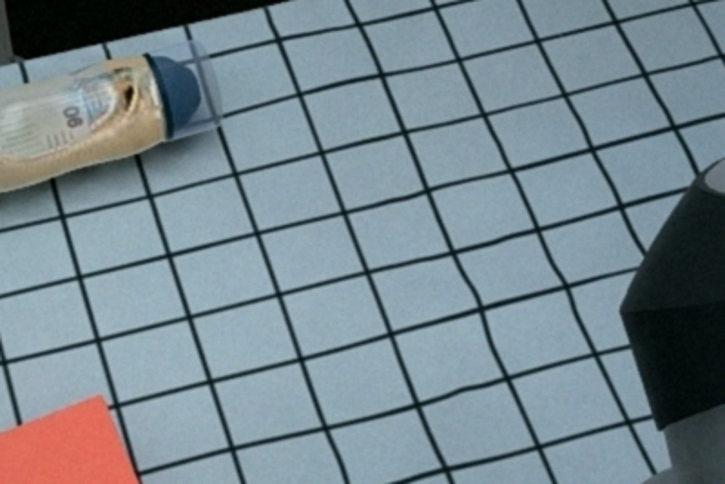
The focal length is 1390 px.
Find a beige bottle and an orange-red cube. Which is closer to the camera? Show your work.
Beige bottle: at (8, 133), depth ~ 67.5 cm
Orange-red cube: at (67, 463), depth ~ 57.4 cm
Compare the depths: 57.4 < 67.5
Closer: orange-red cube
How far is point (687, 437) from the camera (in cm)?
26.3
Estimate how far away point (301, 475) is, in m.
0.649
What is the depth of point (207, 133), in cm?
73.4
